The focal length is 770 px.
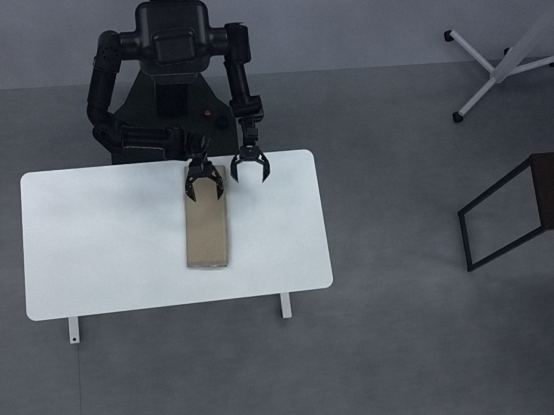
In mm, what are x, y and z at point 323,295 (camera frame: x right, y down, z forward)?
(235, 446, 3892)

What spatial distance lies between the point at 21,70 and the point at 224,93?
3.506 feet

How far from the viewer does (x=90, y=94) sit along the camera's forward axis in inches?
108.39

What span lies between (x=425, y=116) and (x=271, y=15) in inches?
40.57

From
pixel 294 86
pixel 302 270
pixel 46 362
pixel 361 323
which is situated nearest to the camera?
pixel 302 270

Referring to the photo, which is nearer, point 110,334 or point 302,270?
point 302,270

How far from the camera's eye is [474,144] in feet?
13.960

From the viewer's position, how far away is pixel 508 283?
4.046 metres

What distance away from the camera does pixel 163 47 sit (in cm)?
256.4

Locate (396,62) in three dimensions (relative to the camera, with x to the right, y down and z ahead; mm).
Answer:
(677, -821, 4336)

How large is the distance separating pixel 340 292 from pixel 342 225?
1.176ft

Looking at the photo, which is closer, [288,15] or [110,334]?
[110,334]

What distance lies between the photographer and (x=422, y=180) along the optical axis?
163.36 inches

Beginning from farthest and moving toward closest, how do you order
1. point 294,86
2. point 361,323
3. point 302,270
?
point 294,86, point 361,323, point 302,270

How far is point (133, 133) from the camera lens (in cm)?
283.5

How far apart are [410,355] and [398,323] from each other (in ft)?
0.564

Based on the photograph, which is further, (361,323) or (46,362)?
(361,323)

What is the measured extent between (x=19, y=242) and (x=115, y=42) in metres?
1.530

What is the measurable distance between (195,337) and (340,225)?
950 millimetres

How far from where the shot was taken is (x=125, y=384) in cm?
363.7

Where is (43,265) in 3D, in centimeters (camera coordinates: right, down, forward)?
(-90.5, 22.5, 296.7)

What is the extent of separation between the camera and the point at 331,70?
13.994 feet

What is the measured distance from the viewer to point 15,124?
393.0cm
